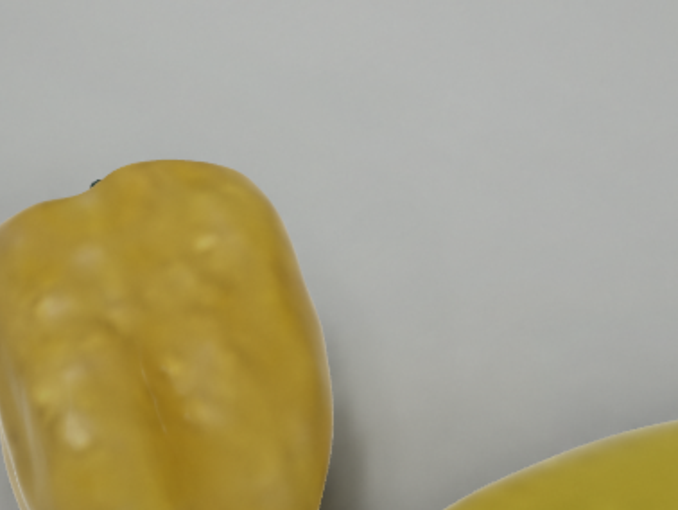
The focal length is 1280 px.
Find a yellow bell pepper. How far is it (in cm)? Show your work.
Location: (219, 419)
Edges: (0, 431), (328, 367)
Apparent size = √((328 - 0)² + (431 - 367)²) = 334 px
Actual size ≈ 6.6 cm
Depth = focal length × actual size / apparent size = 1280 × 6.6 / 334 = 25.3 cm
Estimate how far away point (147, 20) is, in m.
0.39
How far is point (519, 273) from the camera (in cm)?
32.2
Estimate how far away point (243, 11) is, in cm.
38.6
